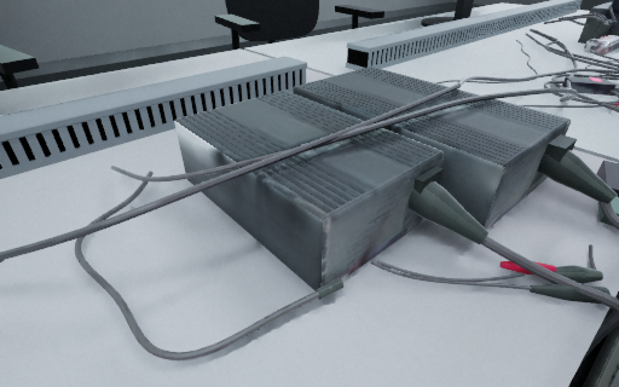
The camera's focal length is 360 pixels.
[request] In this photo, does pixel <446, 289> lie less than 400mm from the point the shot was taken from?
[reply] Yes.
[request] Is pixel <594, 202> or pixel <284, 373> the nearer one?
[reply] pixel <284, 373>
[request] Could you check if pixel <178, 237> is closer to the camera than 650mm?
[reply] Yes.
